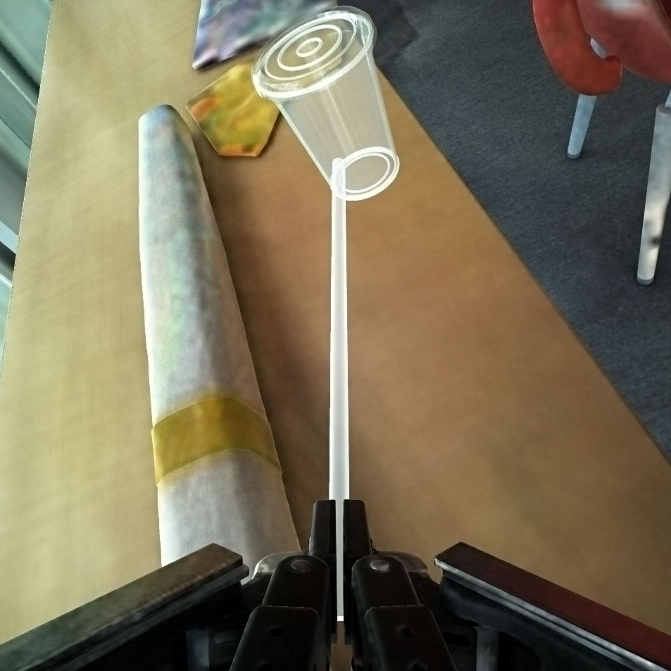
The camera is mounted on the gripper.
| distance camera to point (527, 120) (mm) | 1497 |
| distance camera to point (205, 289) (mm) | 430 |
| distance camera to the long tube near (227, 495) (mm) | 306 |
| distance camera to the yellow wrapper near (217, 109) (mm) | 650 |
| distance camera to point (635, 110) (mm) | 1377 |
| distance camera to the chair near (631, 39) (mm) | 796 |
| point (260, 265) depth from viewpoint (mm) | 491 |
